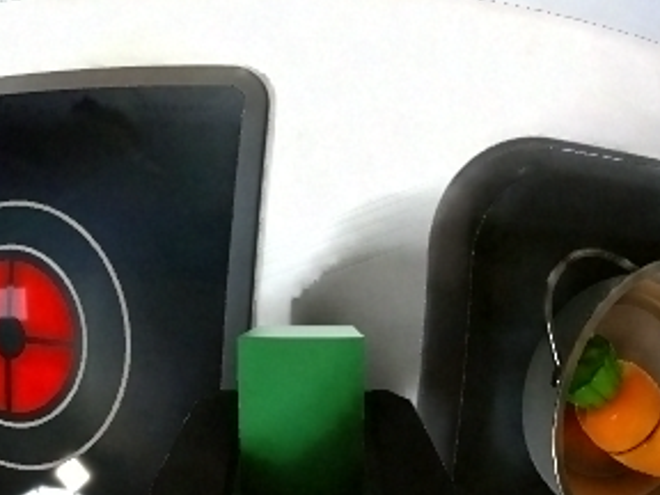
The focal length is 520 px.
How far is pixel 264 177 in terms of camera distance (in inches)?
6.13

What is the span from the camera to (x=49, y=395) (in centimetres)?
14.3

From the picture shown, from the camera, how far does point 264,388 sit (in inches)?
3.97

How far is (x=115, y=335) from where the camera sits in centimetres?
14.6

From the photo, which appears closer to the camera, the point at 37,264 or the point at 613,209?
the point at 37,264

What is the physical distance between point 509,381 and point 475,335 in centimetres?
2.7

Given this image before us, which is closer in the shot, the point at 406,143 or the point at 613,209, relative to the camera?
the point at 406,143

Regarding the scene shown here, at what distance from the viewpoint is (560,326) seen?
0.191 meters

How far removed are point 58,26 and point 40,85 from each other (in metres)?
0.026

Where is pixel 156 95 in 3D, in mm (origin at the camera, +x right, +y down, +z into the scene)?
(-54, -49, 153)

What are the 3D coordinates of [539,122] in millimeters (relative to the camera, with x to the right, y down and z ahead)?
(70, -43, 161)

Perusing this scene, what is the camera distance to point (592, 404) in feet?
0.599

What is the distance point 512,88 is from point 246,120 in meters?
0.088

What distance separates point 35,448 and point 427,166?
0.516ft

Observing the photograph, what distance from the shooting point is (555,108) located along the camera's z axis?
161 mm

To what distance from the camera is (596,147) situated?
157 millimetres
